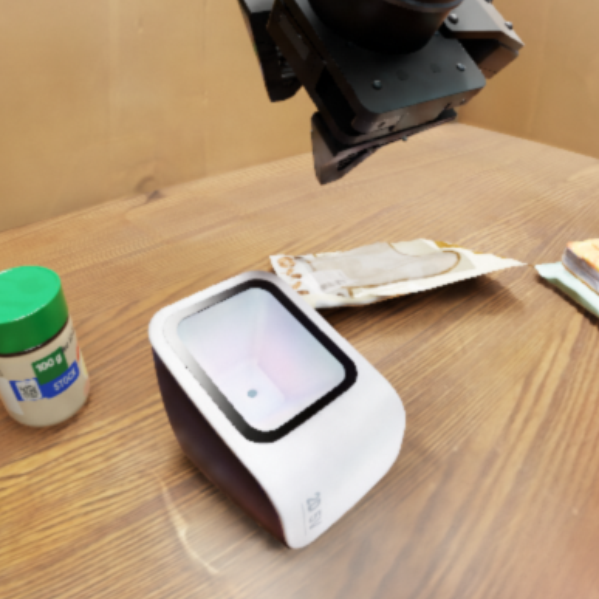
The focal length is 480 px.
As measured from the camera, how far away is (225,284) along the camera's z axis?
25.9cm

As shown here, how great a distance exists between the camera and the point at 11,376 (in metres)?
0.25

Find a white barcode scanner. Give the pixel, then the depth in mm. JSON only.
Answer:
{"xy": [225, 362], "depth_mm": 261}

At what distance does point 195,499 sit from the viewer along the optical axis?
0.811ft

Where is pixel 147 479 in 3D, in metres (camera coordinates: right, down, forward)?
(-0.088, 0.105, 0.257)

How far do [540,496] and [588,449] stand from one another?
5.4 cm

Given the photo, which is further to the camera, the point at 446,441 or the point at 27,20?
the point at 27,20

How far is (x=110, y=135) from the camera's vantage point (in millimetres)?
564

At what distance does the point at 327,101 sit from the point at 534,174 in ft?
2.32

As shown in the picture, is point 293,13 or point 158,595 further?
point 158,595

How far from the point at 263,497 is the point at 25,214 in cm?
51.1

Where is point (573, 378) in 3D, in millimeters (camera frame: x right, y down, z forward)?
(201, 66, 315)

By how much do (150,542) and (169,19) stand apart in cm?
58.2

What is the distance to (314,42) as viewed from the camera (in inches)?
6.20

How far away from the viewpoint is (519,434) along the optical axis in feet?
0.91

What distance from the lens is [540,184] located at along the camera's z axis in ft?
2.26

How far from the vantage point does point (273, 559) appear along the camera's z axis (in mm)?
217

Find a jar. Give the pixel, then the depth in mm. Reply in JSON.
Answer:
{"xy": [48, 393], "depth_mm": 267}

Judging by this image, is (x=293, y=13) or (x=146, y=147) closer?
(x=293, y=13)
